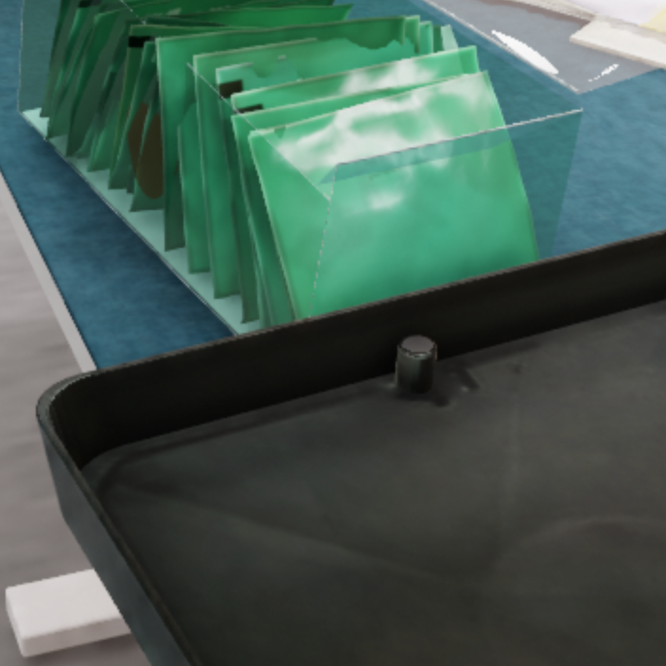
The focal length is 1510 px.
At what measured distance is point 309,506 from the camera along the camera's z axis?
0.455 meters

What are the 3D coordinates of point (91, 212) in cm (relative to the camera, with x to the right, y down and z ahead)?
(-9.7, -4.8, 60.4)

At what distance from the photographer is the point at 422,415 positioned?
0.495m

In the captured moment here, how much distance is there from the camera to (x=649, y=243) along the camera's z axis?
1.791ft

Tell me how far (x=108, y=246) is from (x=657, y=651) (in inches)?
10.64

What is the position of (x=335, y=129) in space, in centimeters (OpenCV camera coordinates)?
(0.1, -6.9, 52.0)

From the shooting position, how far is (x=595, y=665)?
1.354 feet

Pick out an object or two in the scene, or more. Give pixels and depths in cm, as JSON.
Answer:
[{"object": "green sachet", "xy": [453, 67], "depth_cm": 55.7}]

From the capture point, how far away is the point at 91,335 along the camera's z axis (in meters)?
0.531

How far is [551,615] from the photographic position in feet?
1.402

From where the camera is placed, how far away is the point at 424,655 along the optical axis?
40.9 cm

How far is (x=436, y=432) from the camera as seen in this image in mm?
489
